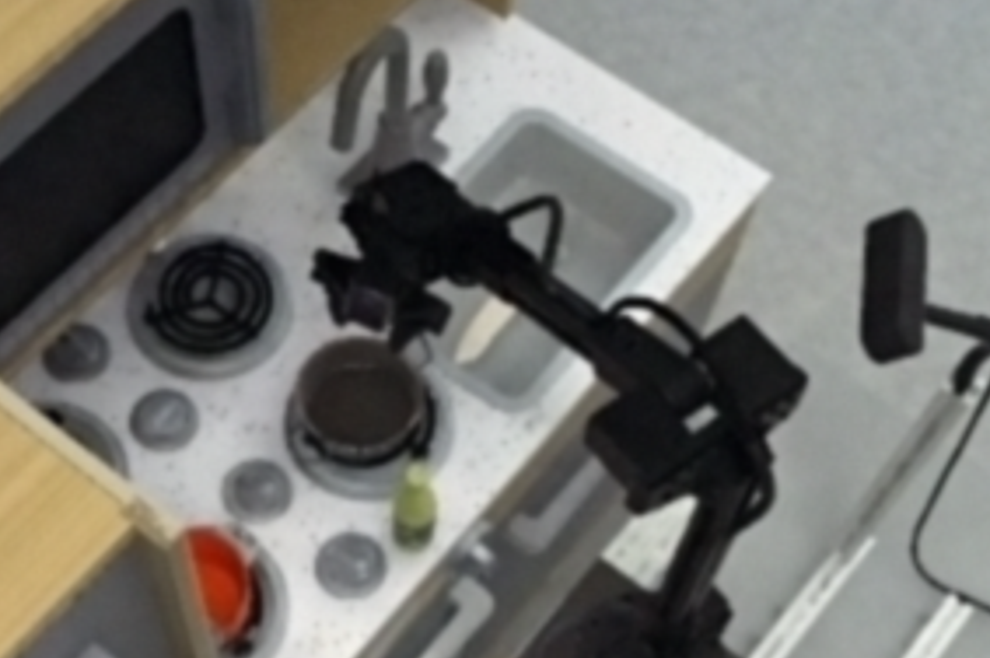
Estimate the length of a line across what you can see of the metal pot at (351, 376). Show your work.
Real size ≈ 9.8 cm
Opposite edges: (295, 402), (422, 396)
Size in the image = √((422 − 295)² + (402 − 396)²) = 127 px
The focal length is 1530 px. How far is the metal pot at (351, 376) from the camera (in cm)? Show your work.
Depth = focal length × real size / size in the image = 1530 × 9.8 / 127 = 118.1 cm
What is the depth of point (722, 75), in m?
2.122
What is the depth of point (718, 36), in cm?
215.1
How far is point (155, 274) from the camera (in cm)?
125.1
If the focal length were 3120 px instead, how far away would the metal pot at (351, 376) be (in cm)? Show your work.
Depth = focal length × real size / size in the image = 3120 × 9.8 / 127 = 240.8 cm
